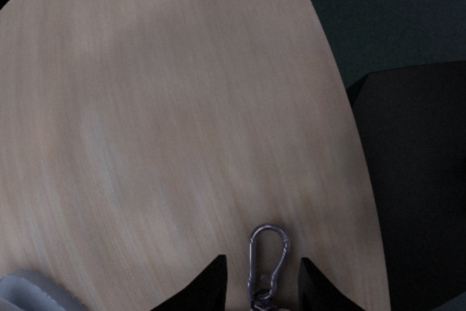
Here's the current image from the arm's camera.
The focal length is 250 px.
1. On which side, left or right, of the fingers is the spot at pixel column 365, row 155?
right
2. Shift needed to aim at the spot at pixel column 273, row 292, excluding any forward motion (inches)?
right 0.2 inches; down 1.3 inches
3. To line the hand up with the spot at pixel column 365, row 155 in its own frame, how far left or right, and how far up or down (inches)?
right 7.5 inches; down 2.8 inches
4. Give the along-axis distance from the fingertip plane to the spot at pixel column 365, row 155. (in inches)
14.5 inches
